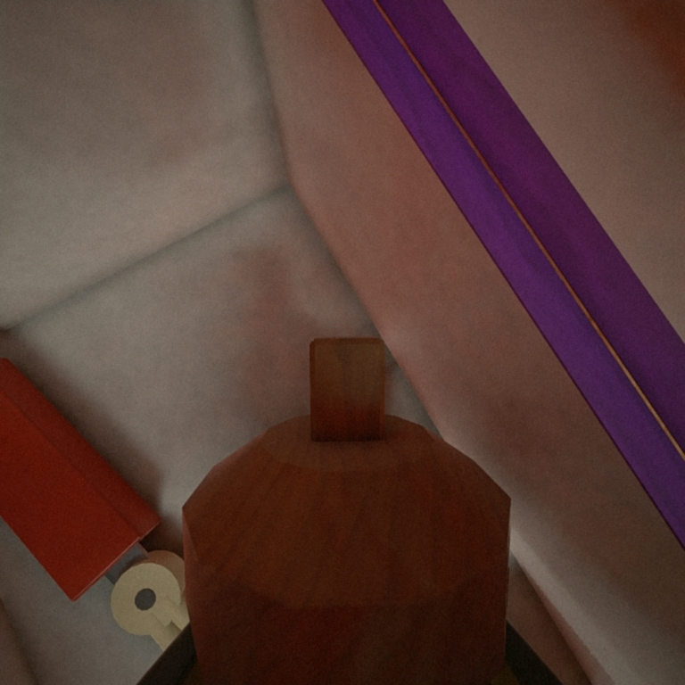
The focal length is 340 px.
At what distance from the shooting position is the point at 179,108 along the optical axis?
0.083 meters

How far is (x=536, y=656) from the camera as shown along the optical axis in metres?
0.062

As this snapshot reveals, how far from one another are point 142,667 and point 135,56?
166mm

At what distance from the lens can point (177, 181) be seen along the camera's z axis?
0.336 feet

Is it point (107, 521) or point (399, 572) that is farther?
point (107, 521)

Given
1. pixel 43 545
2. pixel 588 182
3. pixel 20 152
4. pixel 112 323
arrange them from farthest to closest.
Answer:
1. pixel 112 323
2. pixel 43 545
3. pixel 20 152
4. pixel 588 182

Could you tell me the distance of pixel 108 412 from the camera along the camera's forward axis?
0.391 ft

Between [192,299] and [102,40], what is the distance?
7.4 cm

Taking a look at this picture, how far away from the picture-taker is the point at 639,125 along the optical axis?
0.033 metres

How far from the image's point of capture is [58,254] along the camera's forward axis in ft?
0.339

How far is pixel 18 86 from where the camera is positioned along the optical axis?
6.3 cm

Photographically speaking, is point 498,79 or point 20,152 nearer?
point 498,79

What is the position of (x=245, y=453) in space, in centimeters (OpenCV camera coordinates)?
(-2.1, 2.4, 7.3)

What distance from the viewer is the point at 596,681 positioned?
4.18 inches

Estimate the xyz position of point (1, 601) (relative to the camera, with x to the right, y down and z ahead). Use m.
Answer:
(-0.109, 0.083, 0.110)

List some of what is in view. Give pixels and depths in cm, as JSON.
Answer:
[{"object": "acorn container", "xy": [280, 540], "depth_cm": 5.2}]

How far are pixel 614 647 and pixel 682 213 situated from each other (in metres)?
0.093

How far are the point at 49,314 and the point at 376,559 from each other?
5.43 inches
